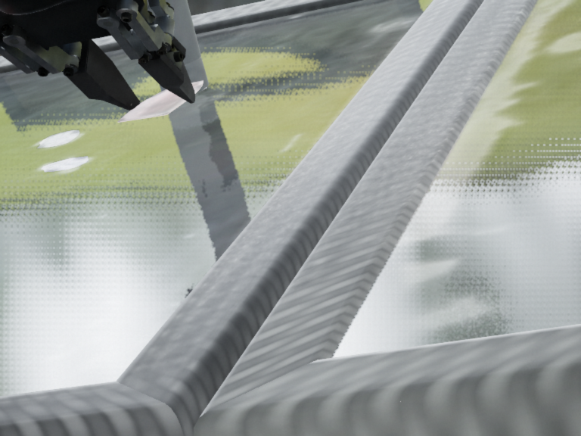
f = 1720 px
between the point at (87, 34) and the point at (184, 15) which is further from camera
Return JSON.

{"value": "point at (184, 15)"}

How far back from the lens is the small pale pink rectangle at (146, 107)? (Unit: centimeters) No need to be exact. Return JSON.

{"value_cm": 92}

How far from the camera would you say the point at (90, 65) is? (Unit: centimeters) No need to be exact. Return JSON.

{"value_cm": 89}

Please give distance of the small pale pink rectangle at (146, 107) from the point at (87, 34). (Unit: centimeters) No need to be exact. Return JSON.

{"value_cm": 9}

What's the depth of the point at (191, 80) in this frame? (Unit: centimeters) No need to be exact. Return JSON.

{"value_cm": 119}

